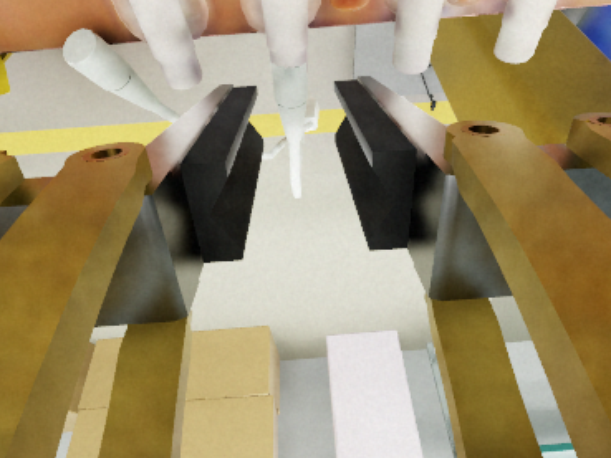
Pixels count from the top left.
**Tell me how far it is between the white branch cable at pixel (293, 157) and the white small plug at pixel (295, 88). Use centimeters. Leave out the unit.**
4

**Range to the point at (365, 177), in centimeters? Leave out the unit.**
9

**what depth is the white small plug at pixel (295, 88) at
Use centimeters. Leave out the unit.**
13

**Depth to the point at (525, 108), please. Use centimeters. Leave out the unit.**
46

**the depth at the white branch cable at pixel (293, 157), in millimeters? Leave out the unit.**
160

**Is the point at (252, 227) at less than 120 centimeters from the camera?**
no

